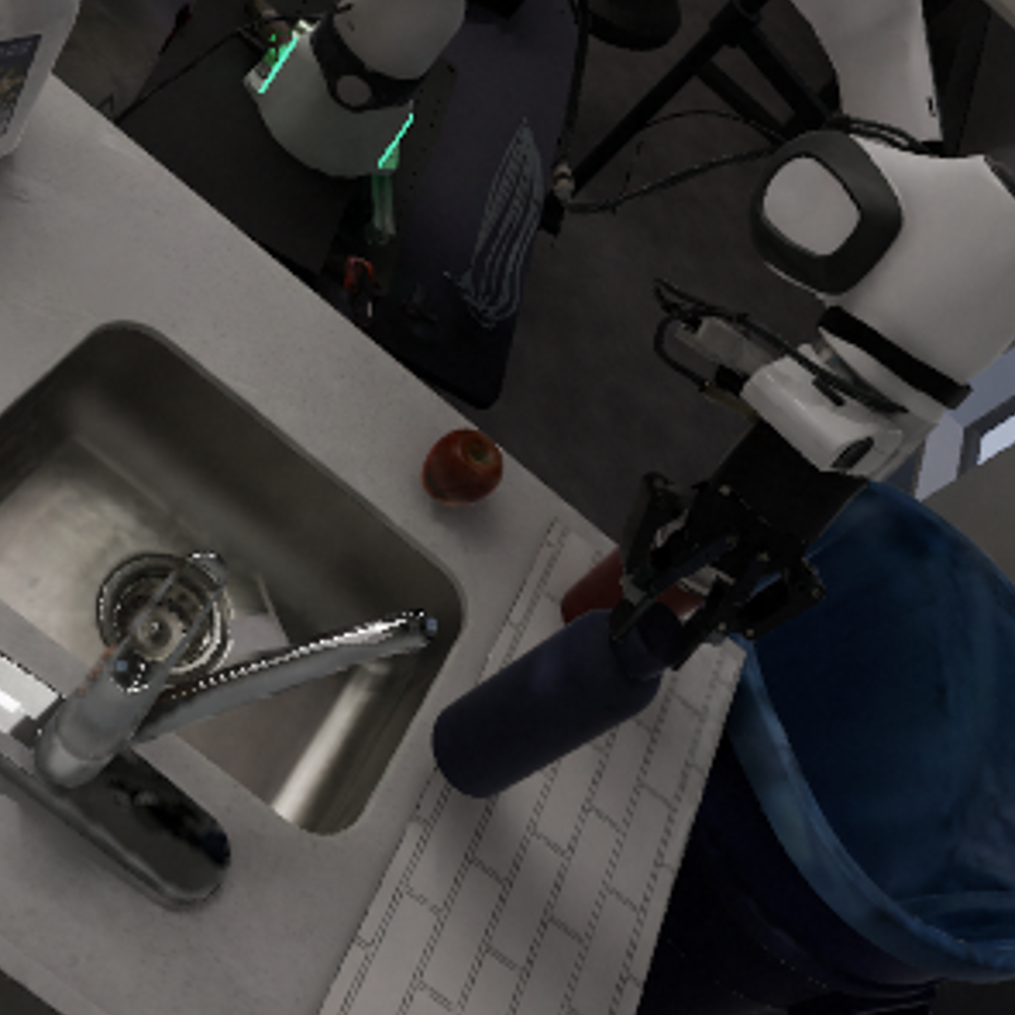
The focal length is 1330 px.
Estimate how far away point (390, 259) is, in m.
1.455
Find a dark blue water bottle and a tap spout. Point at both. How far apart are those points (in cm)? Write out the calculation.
Dark blue water bottle: pixel (535, 693), depth ≈ 86.3 cm
Tap spout: pixel (276, 665), depth ≈ 83.8 cm
Offset across the image ≈ 16.5 cm
Depth offset = 86.3 - 83.8 = 2.5 cm
Distance = sqrt(offset across the image^2 + depth offset^2) = sqrt(16.5^2 + 2.5^2) = 16.7 cm
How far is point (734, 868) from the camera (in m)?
1.325
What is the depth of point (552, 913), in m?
0.977
